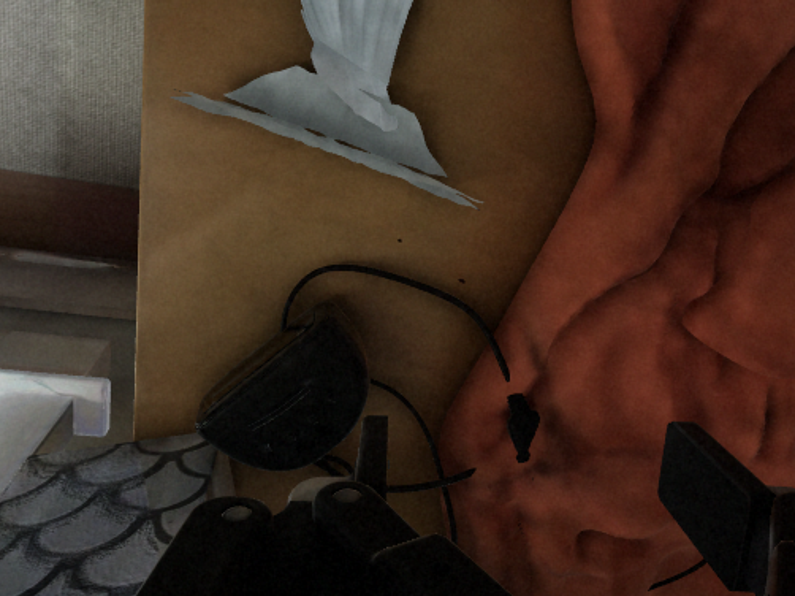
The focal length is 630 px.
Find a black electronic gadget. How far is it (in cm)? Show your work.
Position in the image: (246, 409)
Edges: (225, 454), (362, 343)
Size in pixels = √((362 − 225)² + (454 − 343)²) = 176 px
Physical size ≈ 9.5 cm
Distance = focal length × physical size ÷ size in pixels = 630 × 9.5 ÷ 176 = 34.0 cm
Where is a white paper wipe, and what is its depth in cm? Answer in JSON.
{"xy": [360, 84], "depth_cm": 29.6}
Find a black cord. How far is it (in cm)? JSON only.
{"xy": [285, 314], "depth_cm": 35.5}
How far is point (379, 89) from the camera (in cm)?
29.9
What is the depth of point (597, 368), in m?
0.337
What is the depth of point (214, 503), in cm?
11.0
